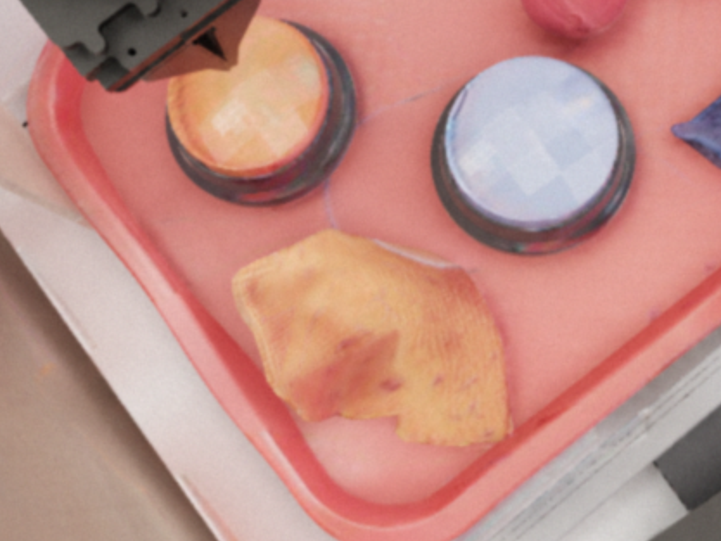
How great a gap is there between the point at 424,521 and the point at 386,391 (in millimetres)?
56

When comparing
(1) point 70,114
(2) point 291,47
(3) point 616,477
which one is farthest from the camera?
(1) point 70,114

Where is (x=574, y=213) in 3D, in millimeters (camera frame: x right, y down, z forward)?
(88, -23, 408)

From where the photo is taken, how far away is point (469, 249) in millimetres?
438

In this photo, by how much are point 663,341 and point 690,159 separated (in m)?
0.083

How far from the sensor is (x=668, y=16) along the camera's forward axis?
1.443ft

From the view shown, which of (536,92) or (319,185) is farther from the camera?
(319,185)

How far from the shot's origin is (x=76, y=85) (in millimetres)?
485

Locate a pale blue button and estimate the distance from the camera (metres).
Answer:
(540, 140), 0.402 metres

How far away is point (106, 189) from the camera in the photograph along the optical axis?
0.468 m

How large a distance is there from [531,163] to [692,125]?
7.7 cm

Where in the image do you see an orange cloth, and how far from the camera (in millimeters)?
(317,311), 425 millimeters

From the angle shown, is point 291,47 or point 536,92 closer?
point 536,92

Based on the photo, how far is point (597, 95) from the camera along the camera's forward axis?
0.406 m

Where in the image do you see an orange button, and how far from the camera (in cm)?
[260, 121], 42.9 cm

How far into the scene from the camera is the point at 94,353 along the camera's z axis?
46.9 cm

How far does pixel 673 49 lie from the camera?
0.437 metres

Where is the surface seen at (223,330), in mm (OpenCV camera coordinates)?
(-60, 27, 451)

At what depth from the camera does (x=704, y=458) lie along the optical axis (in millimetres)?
397

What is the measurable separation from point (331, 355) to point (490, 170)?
103 millimetres
